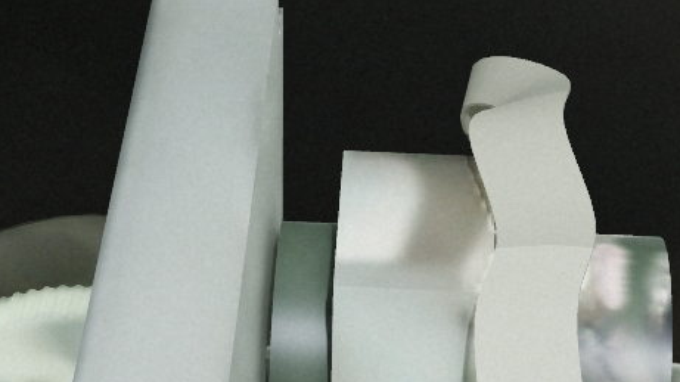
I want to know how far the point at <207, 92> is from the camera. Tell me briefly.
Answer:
The depth is 216 mm.
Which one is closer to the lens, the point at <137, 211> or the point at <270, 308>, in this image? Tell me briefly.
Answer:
That's the point at <137, 211>.
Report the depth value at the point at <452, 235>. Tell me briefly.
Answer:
Approximately 217 mm.
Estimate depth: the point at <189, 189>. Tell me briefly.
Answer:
Depth: 204 mm.
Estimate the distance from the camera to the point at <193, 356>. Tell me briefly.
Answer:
187 mm from the camera.
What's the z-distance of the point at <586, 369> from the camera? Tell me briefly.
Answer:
Somewhere near 225 mm.
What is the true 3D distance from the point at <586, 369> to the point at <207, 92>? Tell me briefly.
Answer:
My estimate is 47 mm.
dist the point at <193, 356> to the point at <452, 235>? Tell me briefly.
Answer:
It comes to 39 mm.
